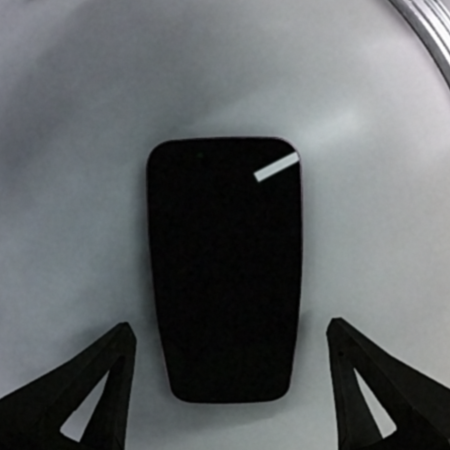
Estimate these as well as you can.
Prompt: What's the minimum gripper opening that fits around the phone at (198, 267)? Use centimetres. A rough figure will do. Return JSON.
Response: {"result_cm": 7}

